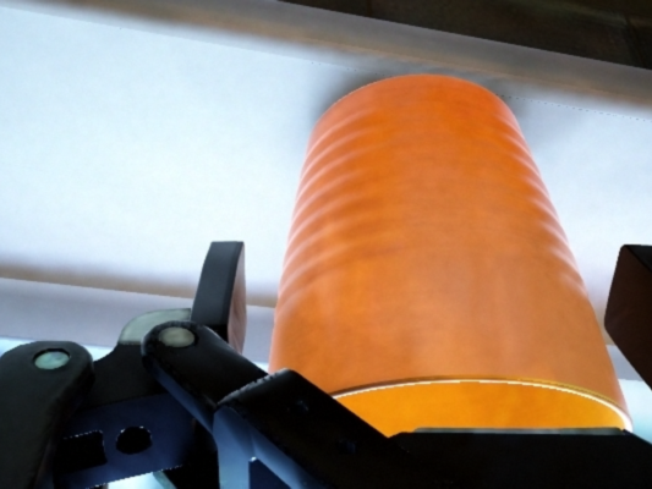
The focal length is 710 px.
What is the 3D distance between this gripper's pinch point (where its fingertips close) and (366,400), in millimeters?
43

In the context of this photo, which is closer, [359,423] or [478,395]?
[359,423]

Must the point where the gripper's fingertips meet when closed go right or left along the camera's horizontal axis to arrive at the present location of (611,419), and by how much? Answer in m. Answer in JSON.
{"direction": "right", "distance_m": 0.037}

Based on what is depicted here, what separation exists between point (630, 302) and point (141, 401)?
4.08 inches

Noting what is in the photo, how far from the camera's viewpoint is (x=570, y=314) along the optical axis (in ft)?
0.442

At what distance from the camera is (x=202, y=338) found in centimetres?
11.2

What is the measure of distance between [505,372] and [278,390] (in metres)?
0.045

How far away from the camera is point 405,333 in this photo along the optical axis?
0.125 meters

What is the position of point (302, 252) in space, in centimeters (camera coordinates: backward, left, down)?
(-15.3, 0.5, 0.2)

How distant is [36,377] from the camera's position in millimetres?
101

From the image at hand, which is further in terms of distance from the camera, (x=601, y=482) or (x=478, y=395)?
(x=478, y=395)

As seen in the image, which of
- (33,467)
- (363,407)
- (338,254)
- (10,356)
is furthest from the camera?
(363,407)

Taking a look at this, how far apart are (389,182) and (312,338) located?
3.7 cm

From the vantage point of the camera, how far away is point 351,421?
0.289 feet

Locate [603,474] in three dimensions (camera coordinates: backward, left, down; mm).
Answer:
(-91, -35, 29)

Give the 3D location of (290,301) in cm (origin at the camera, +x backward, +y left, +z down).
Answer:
(-14.9, 0.7, 1.2)

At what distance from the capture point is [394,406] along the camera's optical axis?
0.191 metres

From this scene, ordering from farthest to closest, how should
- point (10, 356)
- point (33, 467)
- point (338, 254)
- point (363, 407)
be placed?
point (363, 407) → point (338, 254) → point (10, 356) → point (33, 467)

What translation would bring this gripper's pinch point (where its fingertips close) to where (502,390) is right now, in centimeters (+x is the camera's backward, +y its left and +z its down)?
(-1.4, -2.3, 3.4)

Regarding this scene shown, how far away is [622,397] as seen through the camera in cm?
13.4

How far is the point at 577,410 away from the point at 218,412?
0.334 feet

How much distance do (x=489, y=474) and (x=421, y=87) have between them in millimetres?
101

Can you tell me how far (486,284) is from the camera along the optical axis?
13.1 centimetres

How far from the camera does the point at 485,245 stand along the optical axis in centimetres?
13.7

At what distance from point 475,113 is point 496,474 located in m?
0.095

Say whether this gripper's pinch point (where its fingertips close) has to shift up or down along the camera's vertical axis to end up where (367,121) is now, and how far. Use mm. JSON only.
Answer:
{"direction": "up", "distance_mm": 32}

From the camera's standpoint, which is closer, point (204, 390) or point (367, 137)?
point (204, 390)
